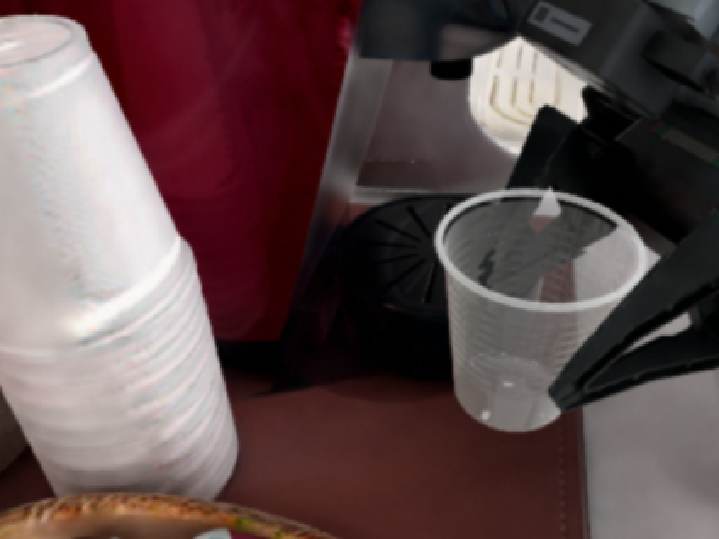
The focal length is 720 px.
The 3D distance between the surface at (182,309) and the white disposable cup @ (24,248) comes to 2.3 inches.
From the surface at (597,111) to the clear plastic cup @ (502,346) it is 4.4 inches.
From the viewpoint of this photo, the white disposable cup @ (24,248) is 8.3 inches away.
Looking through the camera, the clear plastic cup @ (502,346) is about 9.4 inches away.
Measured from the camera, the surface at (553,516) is 11.3 inches away.
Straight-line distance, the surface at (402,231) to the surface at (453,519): 5.8 inches.
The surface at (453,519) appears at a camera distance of 11.4 inches.
